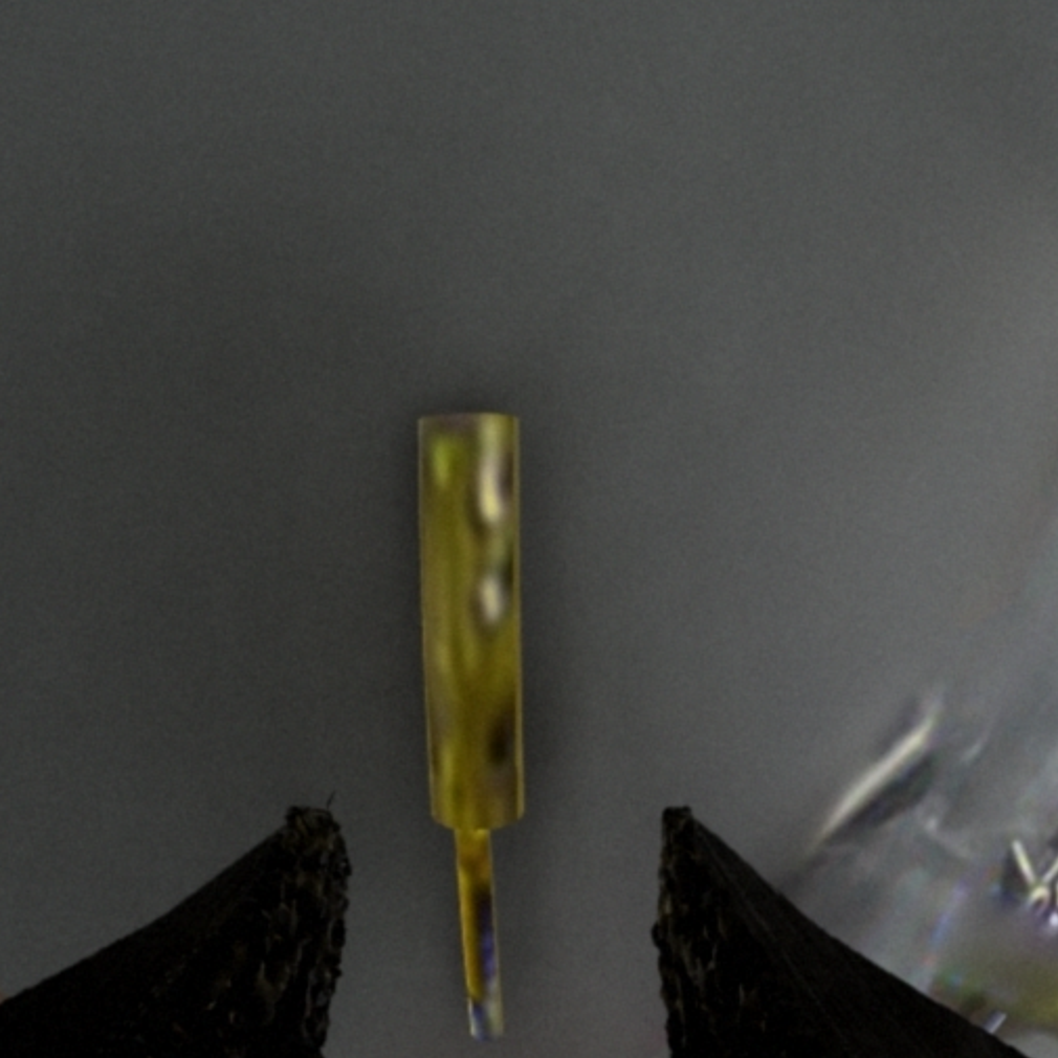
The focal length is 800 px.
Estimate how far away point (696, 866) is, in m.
0.083
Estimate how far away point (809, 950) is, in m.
0.063
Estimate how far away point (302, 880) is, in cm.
8.4
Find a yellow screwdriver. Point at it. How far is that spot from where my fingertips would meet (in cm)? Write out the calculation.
Where the fingertips would meet: at (498, 850), depth ≈ 10.3 cm
Yellow screwdriver: at (480, 635), depth ≈ 12.3 cm
Forward = object depth - fingertip depth = 12.3 - 10.3 = 2.0 cm
Right of the fingertips ≈ -0.4 cm
Down from the fingertips ≈ -2.8 cm
Total distance = √(forward² + right² + down²) = √(2.0² + (-0.4)² + (-2.8)²) = 3.5 cm
